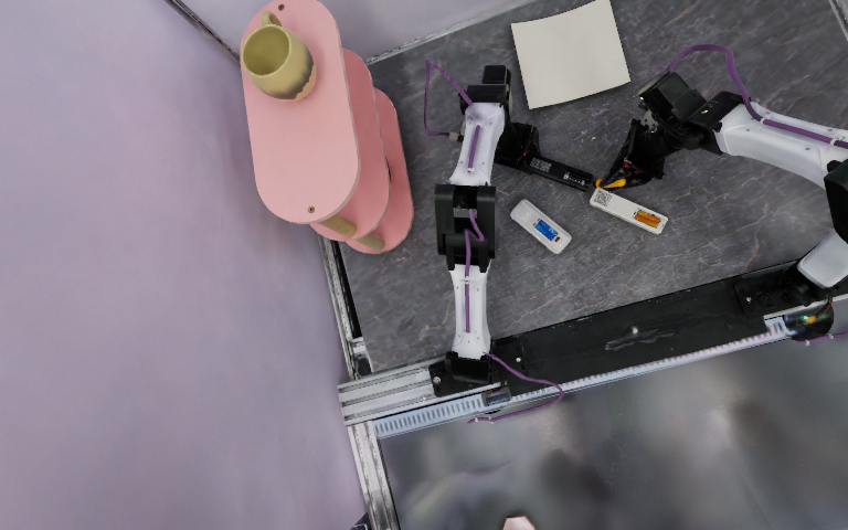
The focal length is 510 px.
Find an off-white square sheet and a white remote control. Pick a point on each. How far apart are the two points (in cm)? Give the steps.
Off-white square sheet: at (576, 70), depth ~ 109.9 cm
White remote control: at (628, 207), depth ~ 103.0 cm
Offset in the image plane ~ 31.2 cm
Depth offset = 109.9 - 103.0 = 6.9 cm
Straight-line distance = sqrt(offset in the image plane**2 + depth offset**2) = sqrt(31.2**2 + 6.9**2) = 32.0 cm
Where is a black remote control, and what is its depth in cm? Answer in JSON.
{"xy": [547, 163], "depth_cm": 108.3}
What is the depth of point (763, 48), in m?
1.028
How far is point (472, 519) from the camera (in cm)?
104.0
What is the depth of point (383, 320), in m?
1.139
